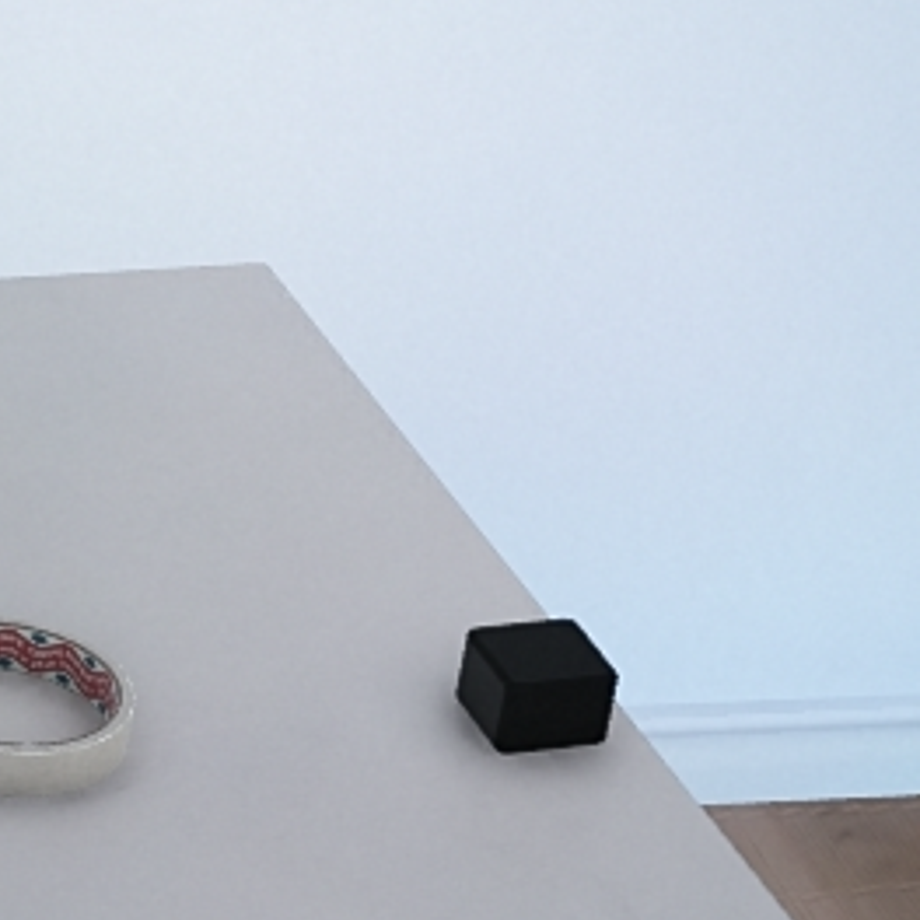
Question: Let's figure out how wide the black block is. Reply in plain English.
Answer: A gripper closing on the black block needs an opening of about 0.06 meters.

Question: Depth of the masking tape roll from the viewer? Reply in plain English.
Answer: The depth of the masking tape roll is 2.23 meters.

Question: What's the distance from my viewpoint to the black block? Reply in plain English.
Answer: In camera coordinates, the black block has a depth of 2.25 meters.

